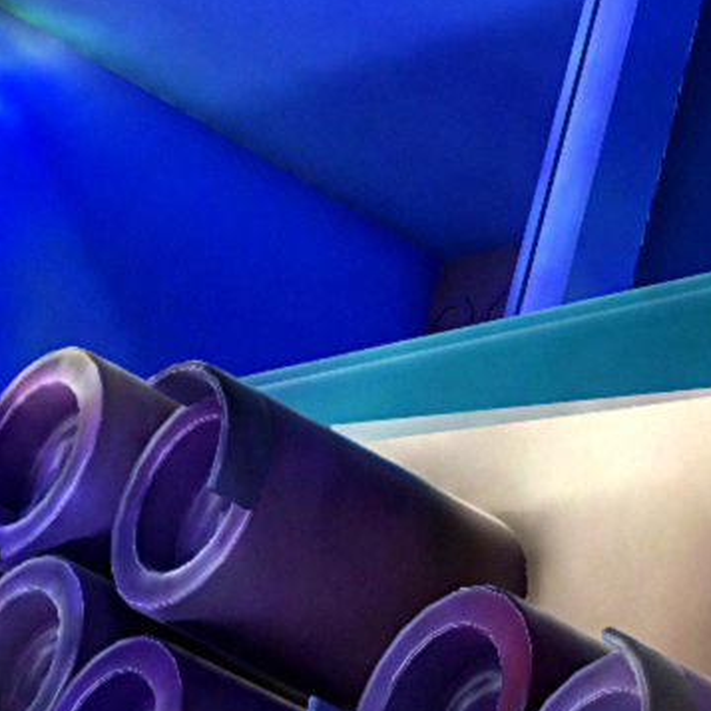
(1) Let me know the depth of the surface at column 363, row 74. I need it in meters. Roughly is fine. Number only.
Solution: 1.4
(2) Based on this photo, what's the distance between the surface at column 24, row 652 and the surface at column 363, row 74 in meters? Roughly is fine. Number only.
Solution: 0.8
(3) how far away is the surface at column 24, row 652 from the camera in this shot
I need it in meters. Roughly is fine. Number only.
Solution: 0.6
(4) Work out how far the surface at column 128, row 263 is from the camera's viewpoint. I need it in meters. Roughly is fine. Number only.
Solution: 1.4
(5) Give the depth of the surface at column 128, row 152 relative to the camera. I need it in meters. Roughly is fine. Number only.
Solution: 1.4
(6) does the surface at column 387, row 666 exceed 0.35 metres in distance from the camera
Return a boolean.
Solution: True
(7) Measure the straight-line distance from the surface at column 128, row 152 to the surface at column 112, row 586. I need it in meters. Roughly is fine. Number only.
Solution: 0.8
